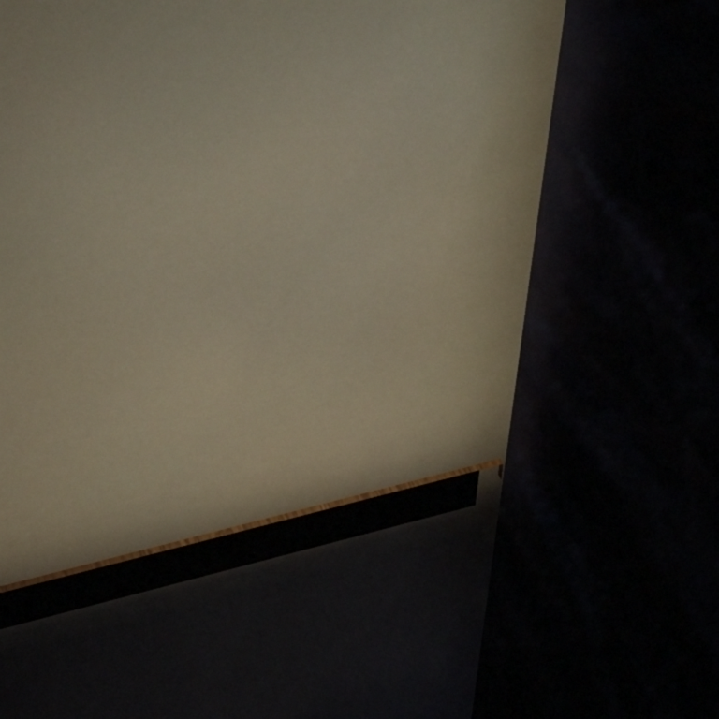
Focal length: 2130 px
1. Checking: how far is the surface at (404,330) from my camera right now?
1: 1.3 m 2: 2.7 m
1
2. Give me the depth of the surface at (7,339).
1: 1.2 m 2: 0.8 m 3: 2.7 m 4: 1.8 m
1
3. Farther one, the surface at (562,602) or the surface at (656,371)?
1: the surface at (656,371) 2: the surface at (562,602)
2
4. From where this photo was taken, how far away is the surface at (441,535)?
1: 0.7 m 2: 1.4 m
2
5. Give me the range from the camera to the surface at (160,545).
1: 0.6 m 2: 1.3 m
2
